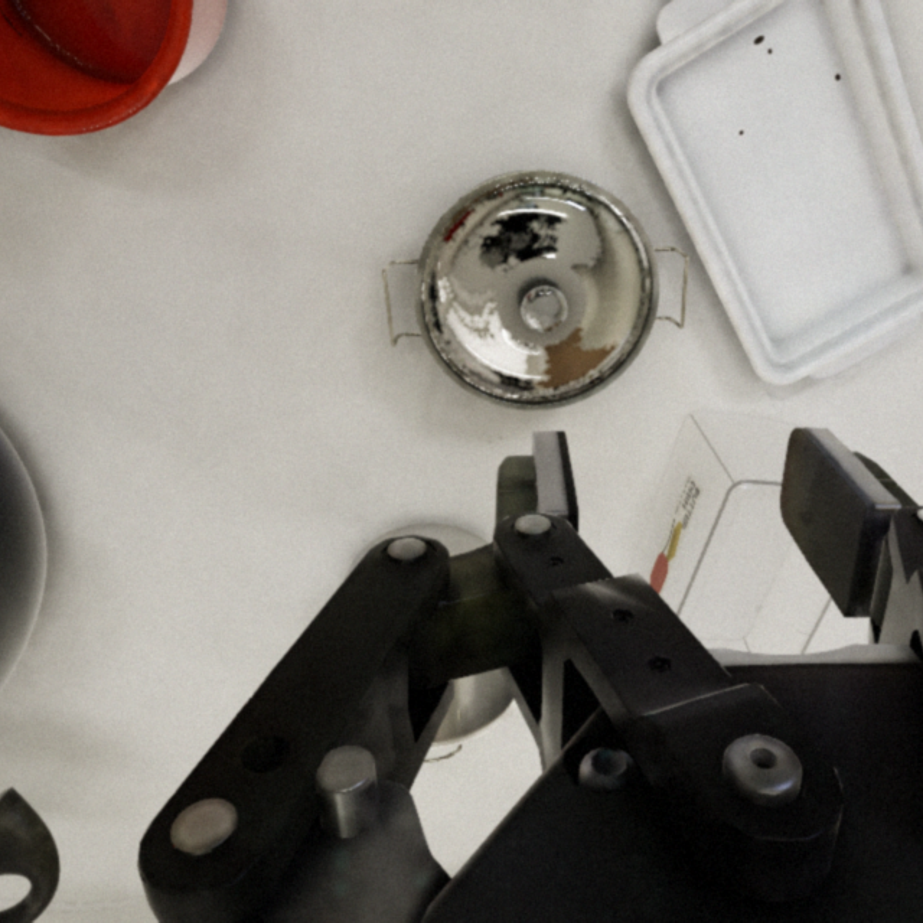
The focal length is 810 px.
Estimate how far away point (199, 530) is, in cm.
40.4
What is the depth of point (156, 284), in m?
0.344
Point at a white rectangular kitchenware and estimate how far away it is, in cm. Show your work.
Position in the image: (854, 212)
Edge pixels: (677, 211), (919, 138)
Size in the image = sqrt((919 - 677)^2 + (211 - 138)^2) = 253 px
Actual size ≈ 10.4 cm
Distance = focal length * actual size / size in the image = 810 * 10.4 / 253 = 33.3 cm
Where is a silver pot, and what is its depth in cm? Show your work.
Position in the image: (475, 391)
Edge pixels: (453, 204), (612, 382)
Size in the image = sqrt((612 - 453)^2 + (382 - 204)^2) = 239 px
Actual size ≈ 10.0 cm
Distance = focal length * actual size / size in the image = 810 * 10.0 / 239 = 33.9 cm
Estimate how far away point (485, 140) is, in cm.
33.3
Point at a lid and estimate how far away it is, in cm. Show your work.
Position in the image: (492, 310)
Edge pixels: (422, 289), (650, 289)
Size in the image = 650 - 422 = 228 px
Actual size ≈ 9.3 cm
Distance = focal length * actual size / size in the image = 810 * 9.3 / 228 = 33.0 cm
